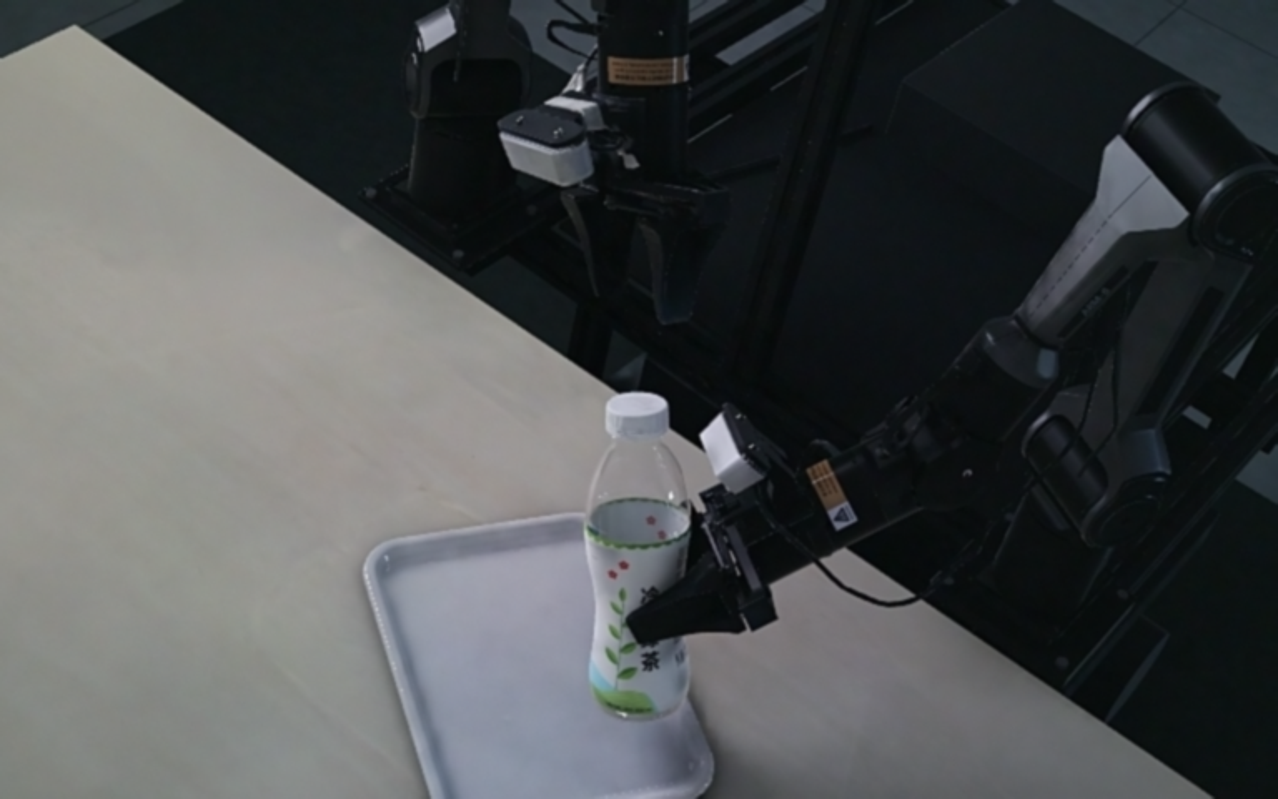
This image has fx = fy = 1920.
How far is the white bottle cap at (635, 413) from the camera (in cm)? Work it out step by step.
True size ≈ 4.0 cm
Opposite edges: (605, 413), (668, 413)
Size in pixels = 668 - 605 = 63 px
Distance = focal length * true size / size in pixels = 1920 * 4.0 / 63 = 121.9 cm
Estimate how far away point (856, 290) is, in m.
1.743
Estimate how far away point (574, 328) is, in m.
1.948
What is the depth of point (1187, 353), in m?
1.274
